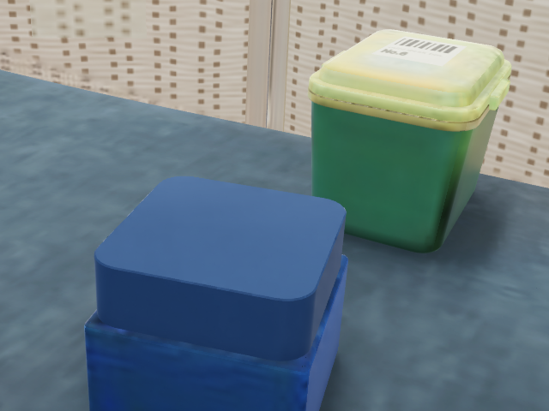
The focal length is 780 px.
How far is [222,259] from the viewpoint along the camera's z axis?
0.202 metres

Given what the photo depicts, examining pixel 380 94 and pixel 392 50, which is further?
pixel 392 50

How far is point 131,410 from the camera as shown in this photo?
213 millimetres

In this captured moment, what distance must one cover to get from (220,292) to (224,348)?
1.6cm

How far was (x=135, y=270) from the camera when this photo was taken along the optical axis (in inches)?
7.67

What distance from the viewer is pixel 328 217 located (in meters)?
0.227

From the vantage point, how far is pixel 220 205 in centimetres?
23.0

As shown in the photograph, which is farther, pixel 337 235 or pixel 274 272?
pixel 337 235

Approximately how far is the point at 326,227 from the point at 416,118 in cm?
9.1

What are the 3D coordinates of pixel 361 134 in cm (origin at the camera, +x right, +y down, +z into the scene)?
(3.4, -2.8, 30.8)

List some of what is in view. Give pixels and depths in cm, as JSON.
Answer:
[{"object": "green container", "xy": [401, 201], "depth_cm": 31.4}]

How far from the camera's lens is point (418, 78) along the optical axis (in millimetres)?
301

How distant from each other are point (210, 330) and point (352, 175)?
13.9cm

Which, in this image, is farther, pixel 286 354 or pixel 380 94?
pixel 380 94

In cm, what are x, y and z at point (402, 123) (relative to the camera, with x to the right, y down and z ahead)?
(4.9, -3.1, 29.9)

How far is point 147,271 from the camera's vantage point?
195 millimetres

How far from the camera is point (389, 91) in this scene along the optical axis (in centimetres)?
29.9

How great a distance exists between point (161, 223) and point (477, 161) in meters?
0.180
